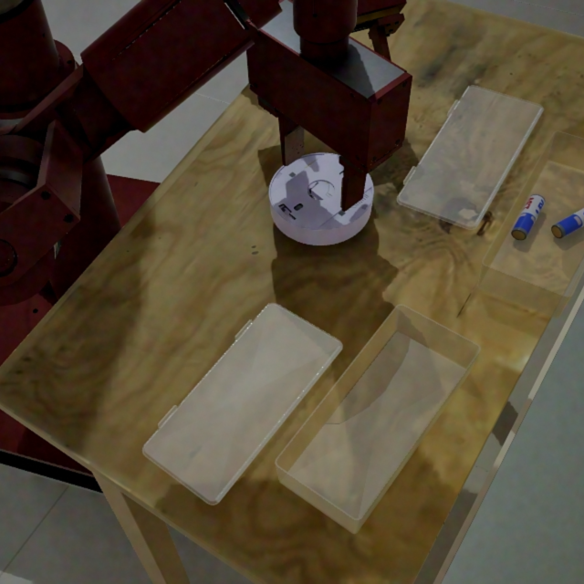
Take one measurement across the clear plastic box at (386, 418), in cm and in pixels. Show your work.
Real size ~ 7.8 cm
Edge pixels: (335, 383), (420, 442)
Apparent size = sqrt((420 - 335)**2 + (442 - 383)**2) = 103 px
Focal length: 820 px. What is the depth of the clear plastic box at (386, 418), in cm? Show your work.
Distance from the camera = focal length * real size / apparent size = 820 * 7.8 / 103 = 62.1 cm
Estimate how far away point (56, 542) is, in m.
1.37
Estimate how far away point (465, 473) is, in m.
0.64
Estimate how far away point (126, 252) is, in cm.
80.6
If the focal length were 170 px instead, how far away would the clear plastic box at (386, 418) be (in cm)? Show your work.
Distance from the camera = focal length * real size / apparent size = 170 * 7.8 / 103 = 12.9 cm
